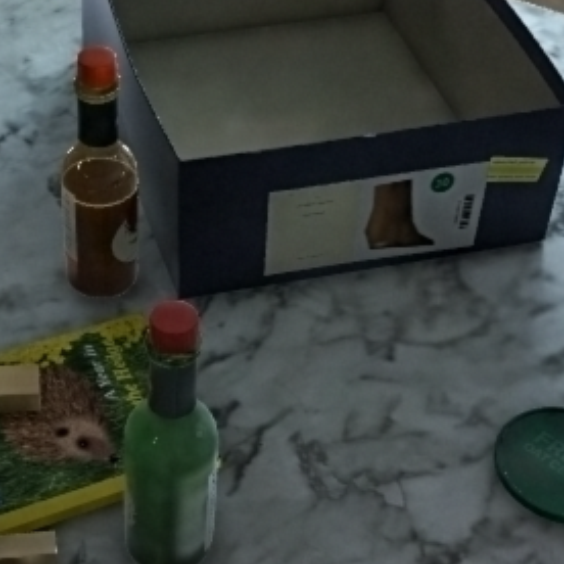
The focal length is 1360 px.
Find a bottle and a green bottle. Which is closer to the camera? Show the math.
Bottle: pixel (86, 166), depth ~ 83.5 cm
Green bottle: pixel (182, 454), depth ~ 67.7 cm
Compare the depths: 67.7 < 83.5
Answer: green bottle
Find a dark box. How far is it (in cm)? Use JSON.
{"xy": [407, 107], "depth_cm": 106.6}
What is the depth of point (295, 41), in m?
1.13
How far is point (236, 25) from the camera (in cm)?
113.9
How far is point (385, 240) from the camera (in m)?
0.91
